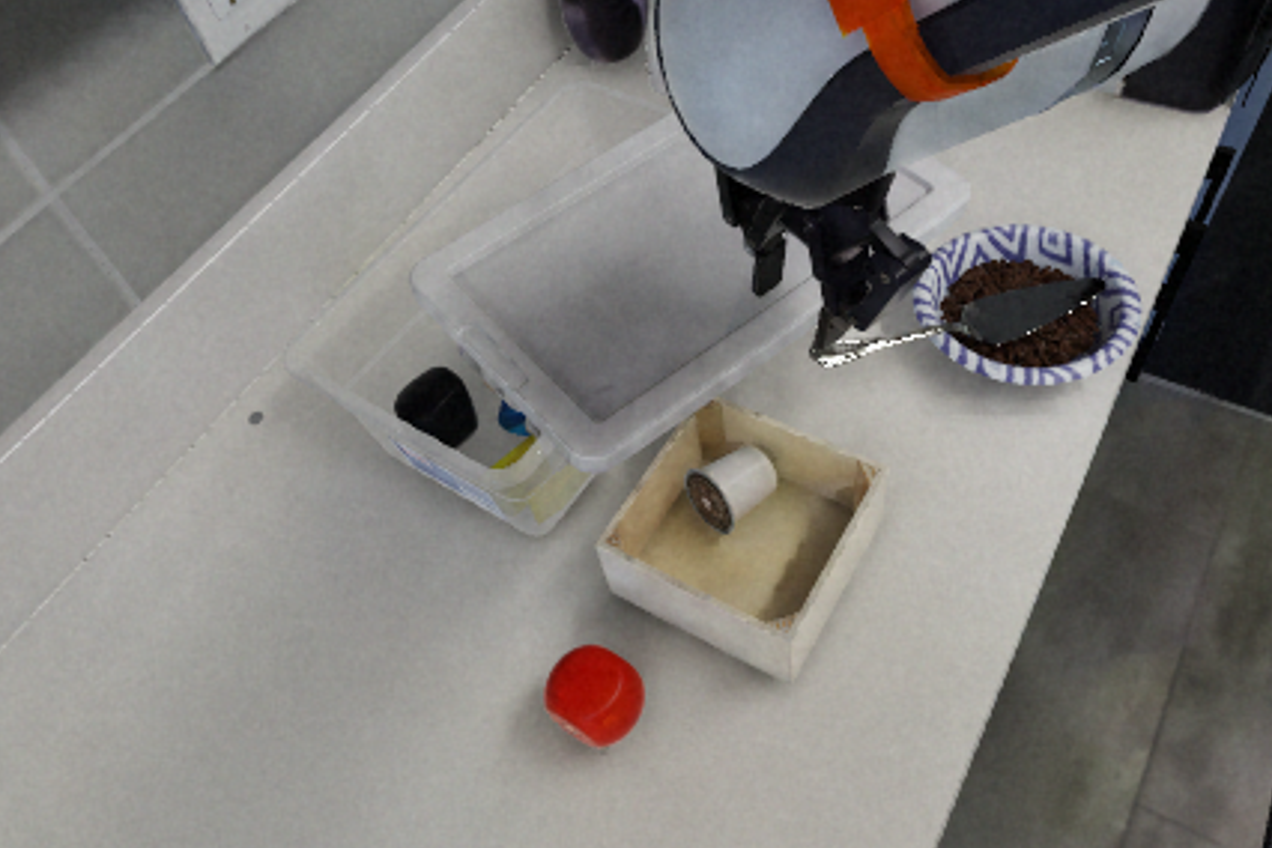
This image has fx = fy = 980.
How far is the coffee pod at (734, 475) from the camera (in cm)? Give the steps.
Physical size ≈ 5.9 cm
Opposite edges: (697, 513), (759, 451)
Apparent size = √((759 - 697)² + (513 - 451)²) = 88 px
Depth = focal length × physical size / apparent size = 980 × 5.9 / 88 = 65.7 cm
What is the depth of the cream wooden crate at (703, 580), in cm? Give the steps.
Physical size ≈ 14.4 cm
Opposite edges: (686, 630), (793, 426)
Apparent size = √((793 - 686)² + (630 - 426)²) = 230 px
Depth = focal length × physical size / apparent size = 980 × 14.4 / 230 = 61.4 cm
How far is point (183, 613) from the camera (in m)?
0.673
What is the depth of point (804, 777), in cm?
56.3
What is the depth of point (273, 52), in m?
0.709
